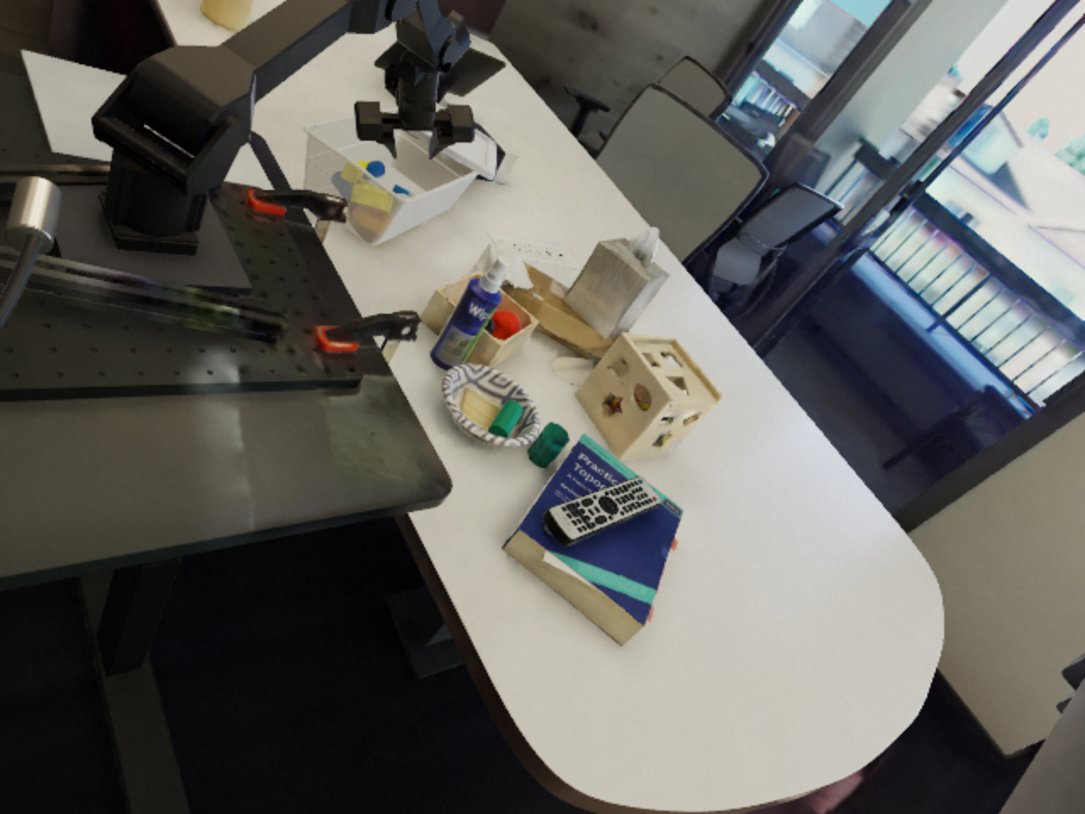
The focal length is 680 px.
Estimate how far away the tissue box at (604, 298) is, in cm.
114.4
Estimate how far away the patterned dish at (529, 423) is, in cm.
92.1
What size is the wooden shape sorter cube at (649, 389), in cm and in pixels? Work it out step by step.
True size ≈ 20.4 cm
Opposite edges: (601, 437), (688, 351)
Size in the image = √((688 - 601)² + (437 - 351)²) = 122 px
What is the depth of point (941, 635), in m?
1.19
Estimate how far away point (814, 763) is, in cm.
82.4
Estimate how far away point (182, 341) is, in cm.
56.0
